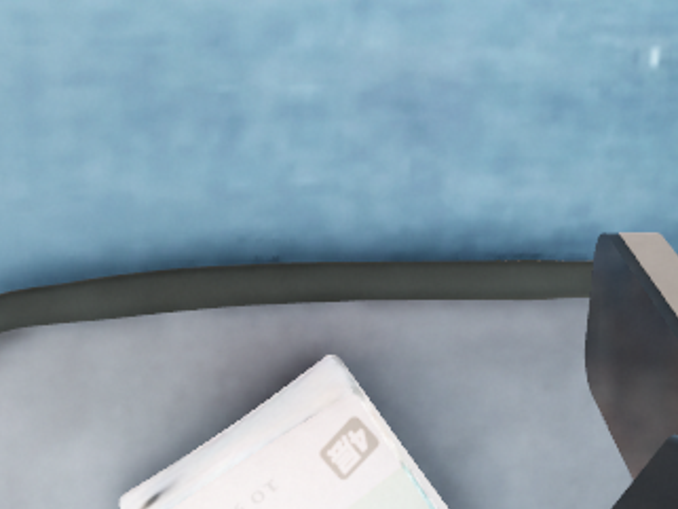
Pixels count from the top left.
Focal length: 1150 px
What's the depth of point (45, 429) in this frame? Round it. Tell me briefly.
The range from the camera to point (45, 429) is 23cm.

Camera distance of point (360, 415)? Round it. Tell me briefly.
From the viewpoint of this photo, point (360, 415) is 22cm away.

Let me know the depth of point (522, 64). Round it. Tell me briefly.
The distance between the lens and point (522, 64) is 23cm.

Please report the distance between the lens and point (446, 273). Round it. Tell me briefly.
Point (446, 273) appears at a camera distance of 23cm.

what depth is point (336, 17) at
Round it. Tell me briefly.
Point (336, 17) is at a depth of 22cm.

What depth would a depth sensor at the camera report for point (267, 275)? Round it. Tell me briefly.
The range from the camera to point (267, 275) is 23cm.

